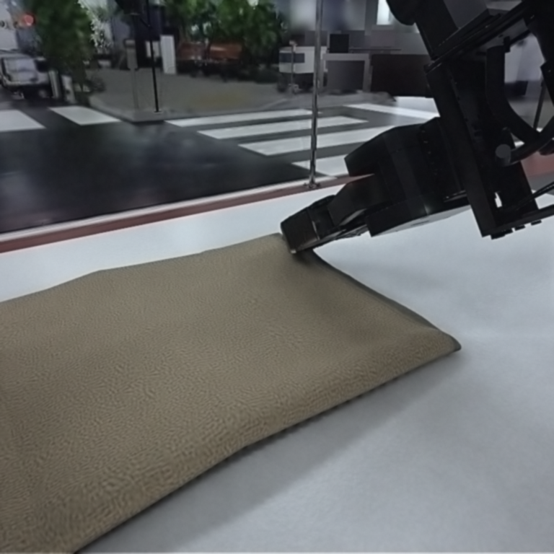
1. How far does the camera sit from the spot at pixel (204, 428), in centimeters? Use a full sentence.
The spot at pixel (204, 428) sits 21.5 cm from the camera.
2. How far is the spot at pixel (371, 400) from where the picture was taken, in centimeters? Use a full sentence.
Judging by eye, the spot at pixel (371, 400) is 27.6 cm from the camera.
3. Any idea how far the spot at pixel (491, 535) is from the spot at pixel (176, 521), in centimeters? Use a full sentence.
A straight line from the spot at pixel (491, 535) to the spot at pixel (176, 521) would be 13.2 cm long.
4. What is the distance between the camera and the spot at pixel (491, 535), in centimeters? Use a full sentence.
Along the camera's viewing axis, the spot at pixel (491, 535) is 20.2 cm out.
